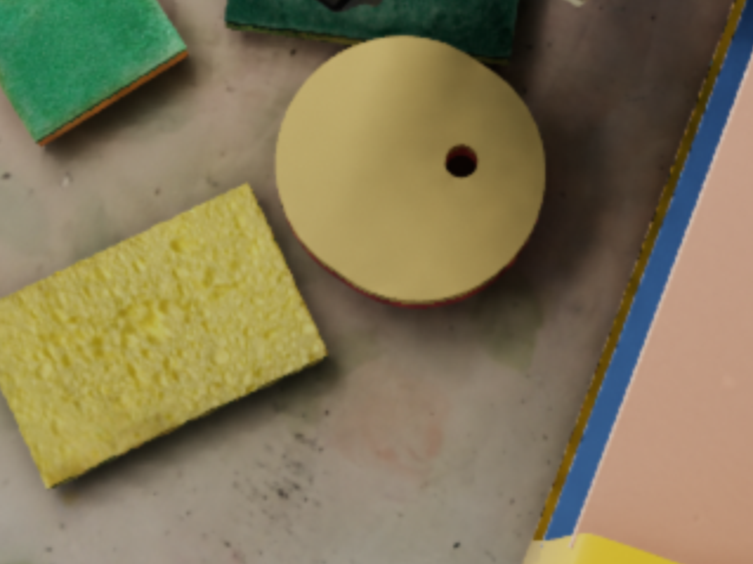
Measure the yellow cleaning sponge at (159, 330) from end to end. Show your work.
Actual span: about 12.0 cm
Edges: (7, 402), (290, 269)
Span in the image = sqrt((290 - 7)^2 + (402 - 269)^2) = 313 px
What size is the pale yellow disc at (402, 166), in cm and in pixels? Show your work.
Actual span: about 10.7 cm
Edges: (295, 95), (523, 247)
Span in the image = sqrt((523 - 295)^2 + (247 - 95)^2) = 274 px
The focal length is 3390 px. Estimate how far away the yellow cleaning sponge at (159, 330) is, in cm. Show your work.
Distance = focal length * actual span / span in the image = 3390 * 12.0 / 313 = 130.0 cm
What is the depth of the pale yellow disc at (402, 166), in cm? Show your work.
Distance = focal length * actual span / span in the image = 3390 * 10.7 / 274 = 132.4 cm
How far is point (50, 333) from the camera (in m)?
1.316
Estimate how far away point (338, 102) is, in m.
1.321
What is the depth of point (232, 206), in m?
1.330
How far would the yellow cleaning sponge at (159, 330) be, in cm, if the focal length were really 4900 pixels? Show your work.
Distance = focal length * actual span / span in the image = 4900 * 12.0 / 313 = 187.9 cm
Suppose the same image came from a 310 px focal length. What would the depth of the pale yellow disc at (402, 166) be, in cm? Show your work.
Distance = focal length * actual span / span in the image = 310 * 10.7 / 274 = 12.1 cm
